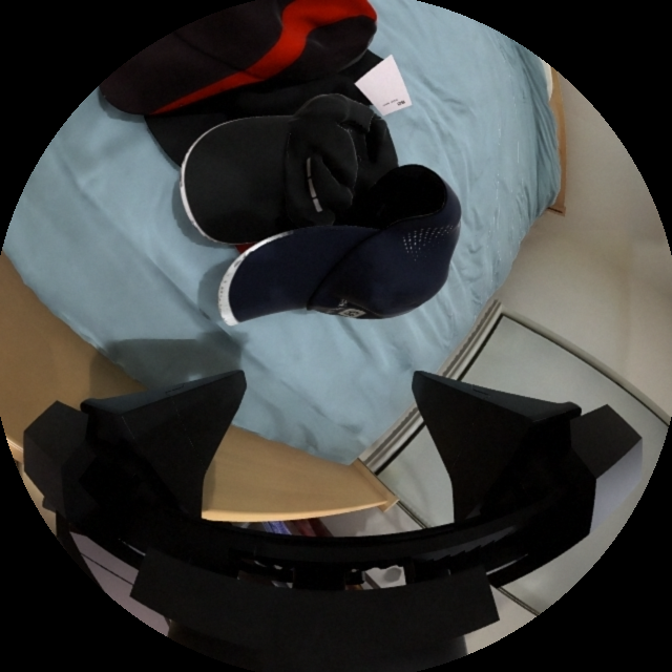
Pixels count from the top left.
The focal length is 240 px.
The actual distance between the navy cap @ x=344, y=272 and pixel x=195, y=165 is close to 0.142 m.
Between pixel x=348, y=170 and pixel x=564, y=337, the distance is 1.508 m.
Checking pixel x=295, y=438 against the navy cap @ x=344, y=272, the farther from the camera turns out to be pixel x=295, y=438.
In camera coordinates, pixel x=564, y=337 has a depth of 0.913 m.
Measured point to point, pixel x=295, y=438 and pixel x=208, y=155 are 0.445 m apart.
The image puts pixel x=195, y=165 at a depth of 0.122 m.
